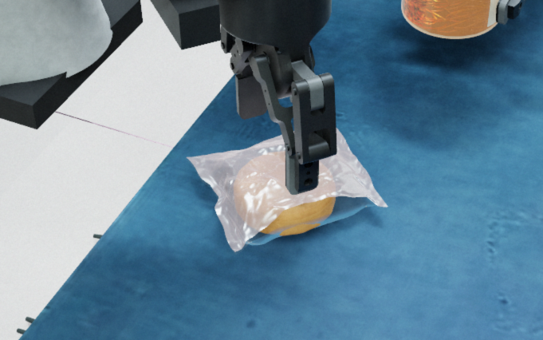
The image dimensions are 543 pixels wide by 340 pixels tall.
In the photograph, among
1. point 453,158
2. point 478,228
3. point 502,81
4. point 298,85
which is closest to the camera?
point 298,85

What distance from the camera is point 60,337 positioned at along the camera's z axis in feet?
2.411

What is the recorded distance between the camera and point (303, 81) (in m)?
0.686

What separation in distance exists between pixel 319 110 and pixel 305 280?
13.3cm

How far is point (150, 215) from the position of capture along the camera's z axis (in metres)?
0.821

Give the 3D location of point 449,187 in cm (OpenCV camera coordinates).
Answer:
(13.4, 1.3, 83.7)

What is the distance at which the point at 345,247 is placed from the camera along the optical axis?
2.601ft

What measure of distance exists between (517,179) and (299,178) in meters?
0.195

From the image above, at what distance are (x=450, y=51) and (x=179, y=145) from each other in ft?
0.850

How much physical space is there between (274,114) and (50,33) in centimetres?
26.5

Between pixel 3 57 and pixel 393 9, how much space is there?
0.355 m

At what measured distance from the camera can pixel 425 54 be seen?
967mm

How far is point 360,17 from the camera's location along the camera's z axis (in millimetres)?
1013

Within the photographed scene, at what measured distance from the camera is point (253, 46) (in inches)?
29.23

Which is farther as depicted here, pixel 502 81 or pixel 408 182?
pixel 502 81

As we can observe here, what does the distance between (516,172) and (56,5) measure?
1.268ft

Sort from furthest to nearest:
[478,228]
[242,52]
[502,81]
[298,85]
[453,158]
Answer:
1. [502,81]
2. [453,158]
3. [478,228]
4. [242,52]
5. [298,85]

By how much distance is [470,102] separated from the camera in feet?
3.001

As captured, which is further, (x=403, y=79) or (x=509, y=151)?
(x=403, y=79)

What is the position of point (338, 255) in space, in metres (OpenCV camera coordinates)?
(0.047, 0.061, 0.786)

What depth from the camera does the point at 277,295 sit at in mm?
759

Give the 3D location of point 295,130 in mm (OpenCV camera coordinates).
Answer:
(15, -25, 708)
